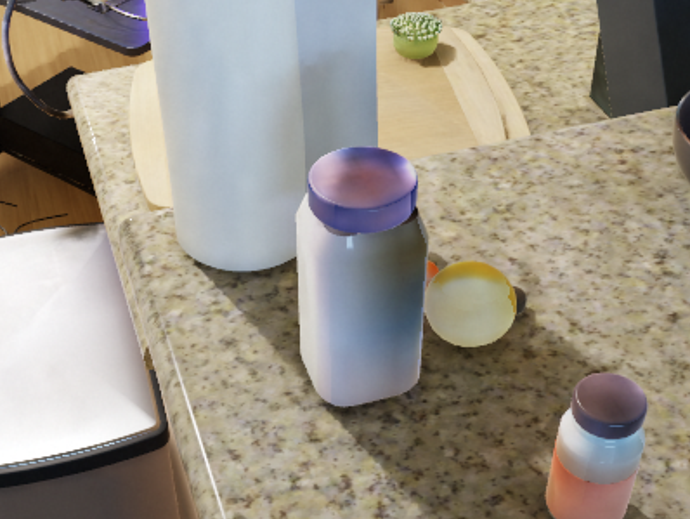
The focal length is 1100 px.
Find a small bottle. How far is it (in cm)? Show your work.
Location: (593, 466)
Opposite edges: (555, 443), (639, 463)
Apparent span = sqrt((639 - 555)^2 + (463 - 443)^2) = 86 px
True span: about 5.0 cm
Depth = focal length * true span / apparent span = 1100 * 5.0 / 86 = 64.0 cm
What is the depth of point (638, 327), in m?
0.85
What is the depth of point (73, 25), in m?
1.75
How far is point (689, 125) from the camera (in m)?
0.98
